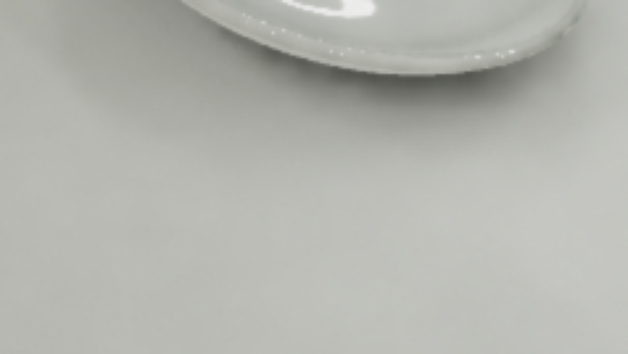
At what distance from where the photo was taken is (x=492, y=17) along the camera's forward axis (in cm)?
20.5

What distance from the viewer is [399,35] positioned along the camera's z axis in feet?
0.634

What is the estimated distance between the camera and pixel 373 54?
0.543 ft

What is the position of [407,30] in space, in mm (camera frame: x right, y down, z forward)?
(24, -38, 195)

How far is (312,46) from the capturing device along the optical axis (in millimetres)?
164

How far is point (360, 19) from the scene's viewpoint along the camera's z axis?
0.638 ft

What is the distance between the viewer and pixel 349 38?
0.188 meters

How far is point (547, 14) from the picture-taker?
0.198m

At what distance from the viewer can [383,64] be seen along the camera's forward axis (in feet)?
0.544

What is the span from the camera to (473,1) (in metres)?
0.210

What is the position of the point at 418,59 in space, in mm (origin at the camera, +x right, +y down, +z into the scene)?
(23, -26, 167)
